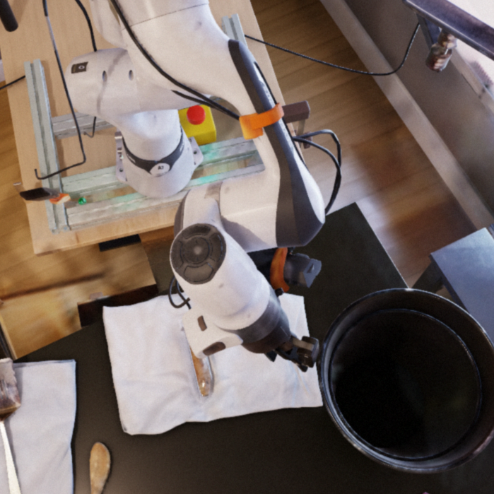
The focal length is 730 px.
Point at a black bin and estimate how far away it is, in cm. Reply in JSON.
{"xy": [387, 392], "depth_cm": 135.7}
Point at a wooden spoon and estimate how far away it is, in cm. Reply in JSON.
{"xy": [99, 461], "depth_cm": 134.6}
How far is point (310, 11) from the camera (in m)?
2.611
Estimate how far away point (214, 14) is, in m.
1.727
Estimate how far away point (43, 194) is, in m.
1.455
